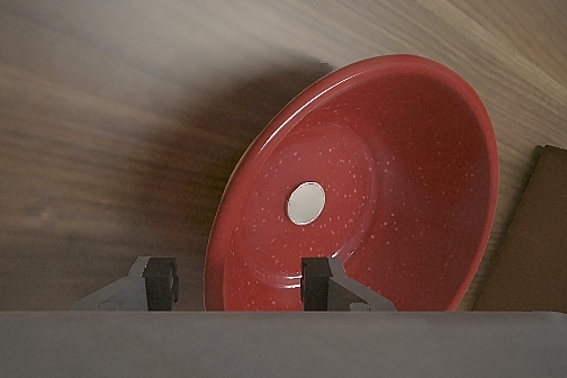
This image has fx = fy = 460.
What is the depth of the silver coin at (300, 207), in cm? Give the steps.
True span ≈ 2.4 cm
Edges: (289, 219), (321, 187)
Span in pixels = √((321 - 289)² + (219 - 187)²) = 45 px
Distance = focal length · true span / span in pixels = 460 · 2.4 / 45 = 24.5 cm
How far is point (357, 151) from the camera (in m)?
0.249
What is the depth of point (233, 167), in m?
0.216
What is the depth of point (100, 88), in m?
0.176
